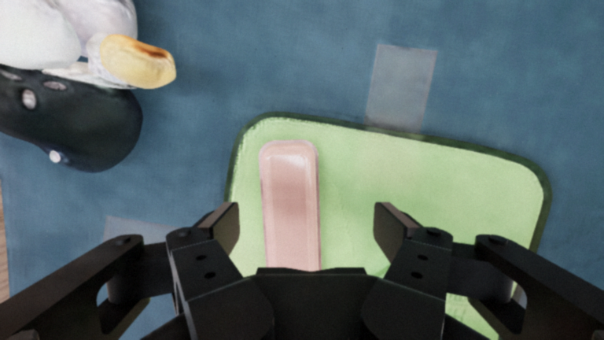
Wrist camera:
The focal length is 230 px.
Question: Please compute the straight-line distance between the pink case at column 292, row 223 and the spot at column 437, row 175. Use inches.
Answer: 5.5 inches

Question: What is the distance between the spot at column 47, row 5 and the clear tape at column 388, row 94, measured point to point? Use inches.
Answer: 8.9 inches

Question: what's the real distance the spot at column 514, row 234 to the spot at column 27, row 18
Use inches.
Answer: 15.0 inches

